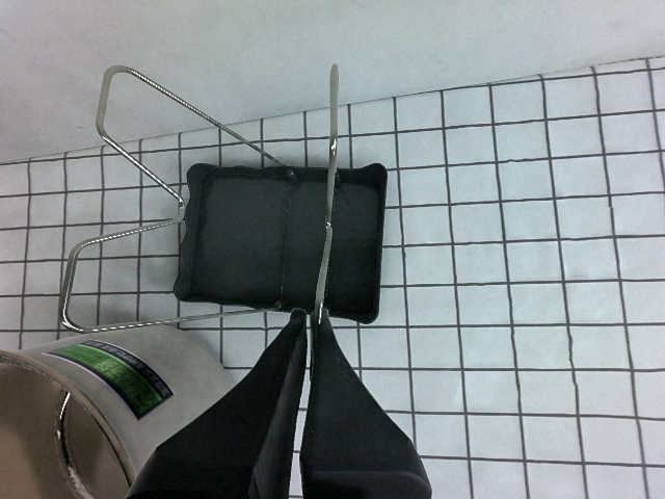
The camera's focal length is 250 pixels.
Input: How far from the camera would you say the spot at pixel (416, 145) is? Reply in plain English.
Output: The depth of the spot at pixel (416, 145) is 25.6 cm.
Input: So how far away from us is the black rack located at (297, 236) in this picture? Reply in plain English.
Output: In camera coordinates, the black rack located at (297, 236) has a depth of 25.6 cm.
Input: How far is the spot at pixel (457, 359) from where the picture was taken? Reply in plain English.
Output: Relative to the camera, the spot at pixel (457, 359) sits at a depth of 23.6 cm.
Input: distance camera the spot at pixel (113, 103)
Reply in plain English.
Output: The z-distance from the camera to the spot at pixel (113, 103) is 23.1 cm.
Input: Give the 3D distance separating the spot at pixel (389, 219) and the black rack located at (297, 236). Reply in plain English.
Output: The straight-line distance between the spot at pixel (389, 219) and the black rack located at (297, 236) is 9.4 cm.
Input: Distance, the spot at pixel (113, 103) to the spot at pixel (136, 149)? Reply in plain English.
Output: The actual distance between the spot at pixel (113, 103) and the spot at pixel (136, 149) is close to 6.1 cm.
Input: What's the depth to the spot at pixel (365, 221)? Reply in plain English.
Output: The estimated depth of the spot at pixel (365, 221) from the camera is 25.0 cm.
